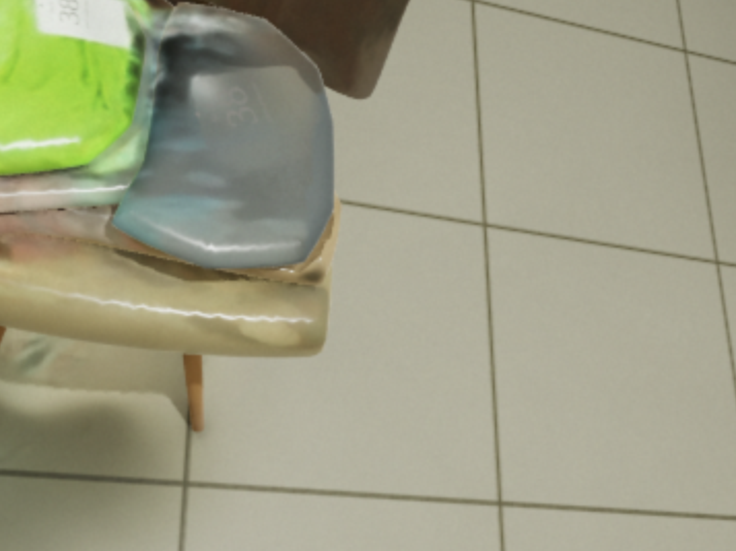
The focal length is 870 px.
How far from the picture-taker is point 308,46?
2.887 ft

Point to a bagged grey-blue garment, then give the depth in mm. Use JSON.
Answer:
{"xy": [266, 102], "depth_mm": 715}

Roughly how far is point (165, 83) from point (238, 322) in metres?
0.196

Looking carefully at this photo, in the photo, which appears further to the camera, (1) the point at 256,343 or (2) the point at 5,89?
(1) the point at 256,343

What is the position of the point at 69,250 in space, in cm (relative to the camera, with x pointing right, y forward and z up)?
(-23.8, 68.5, 1.8)

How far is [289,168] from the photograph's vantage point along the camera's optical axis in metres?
0.696

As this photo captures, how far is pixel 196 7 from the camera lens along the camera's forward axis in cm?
73.2

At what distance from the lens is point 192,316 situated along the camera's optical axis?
698 mm

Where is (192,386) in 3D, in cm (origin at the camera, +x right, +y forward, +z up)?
(-22.0, 106.4, -14.0)

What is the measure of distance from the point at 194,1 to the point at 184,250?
0.826 feet

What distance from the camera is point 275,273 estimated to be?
2.318 ft

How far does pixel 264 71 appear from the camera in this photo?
2.386 ft

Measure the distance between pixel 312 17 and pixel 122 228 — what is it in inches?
13.57

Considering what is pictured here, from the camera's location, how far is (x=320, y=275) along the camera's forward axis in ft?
2.338

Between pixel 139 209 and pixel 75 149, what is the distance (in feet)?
0.198

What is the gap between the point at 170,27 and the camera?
0.717 meters
